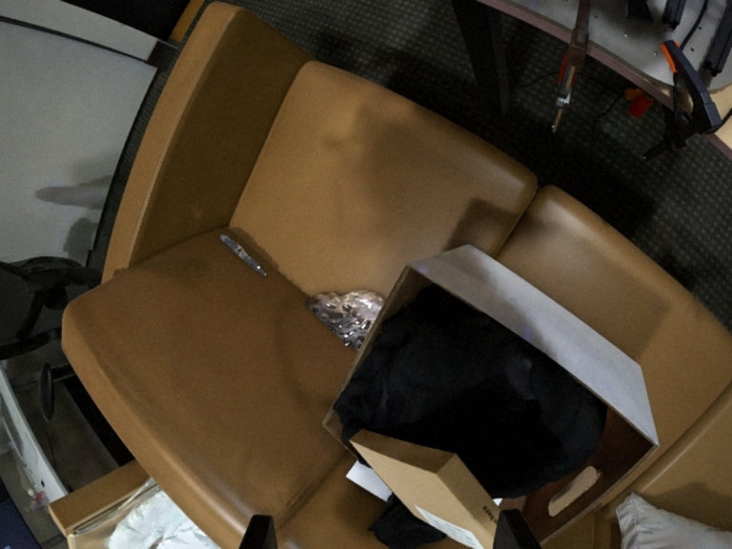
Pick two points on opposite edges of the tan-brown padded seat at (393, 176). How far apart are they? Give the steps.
Actual size ≈ 42.4 cm
Edge pixels: (335, 294), (427, 109)
Apparent size = sqrt((427 - 335)^2 + (294 - 109)^2) = 207 px
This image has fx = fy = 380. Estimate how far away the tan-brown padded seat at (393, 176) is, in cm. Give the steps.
Distance = focal length * actual size / apparent size = 380 * 42.4 / 207 = 77.8 cm
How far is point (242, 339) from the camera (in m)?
0.670
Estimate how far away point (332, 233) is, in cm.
77.9
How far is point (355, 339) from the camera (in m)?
0.754
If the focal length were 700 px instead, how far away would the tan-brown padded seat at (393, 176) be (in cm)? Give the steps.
Distance = focal length * actual size / apparent size = 700 * 42.4 / 207 = 143.4 cm
